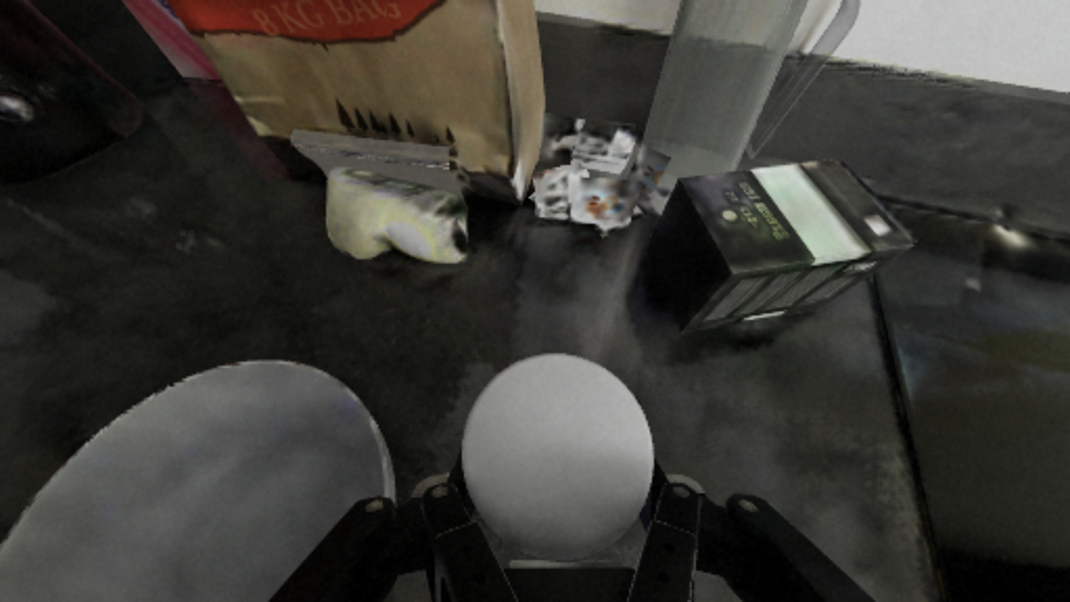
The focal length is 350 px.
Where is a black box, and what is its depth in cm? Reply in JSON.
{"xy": [759, 268], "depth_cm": 21.6}
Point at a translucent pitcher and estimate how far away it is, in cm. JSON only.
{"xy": [709, 61], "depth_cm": 26.1}
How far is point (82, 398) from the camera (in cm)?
25.5
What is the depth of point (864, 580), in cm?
20.8
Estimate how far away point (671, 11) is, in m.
0.34
